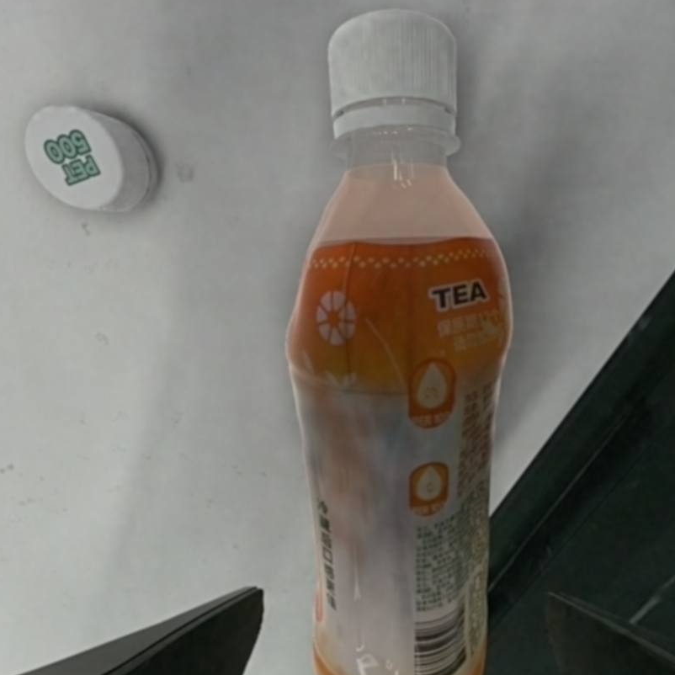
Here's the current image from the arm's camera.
> What distance separates the orange bottle at (x=368, y=409) from the camera? Measure in m.
0.068 m.
> i need the depth for the surface at (x=621, y=391)
Measure in m.
0.120 m.
> If I'm looking through this camera, how far away is the surface at (x=484, y=147)? Measure in m.
0.095 m.
> Looking at this photo, what's the depth of the surface at (x=197, y=81)? Measure in m.
0.111 m.
> So how far away from us is the surface at (x=321, y=87) in this picture? Measure in m.
0.102 m.
> depth from camera for the surface at (x=281, y=50)
Measure in m.
0.101 m.
> Please report the distance between the lens and the surface at (x=266, y=4). Measure in m.
0.098 m.
> Give me the depth of the surface at (x=72, y=16). Measure in m.
0.113 m.
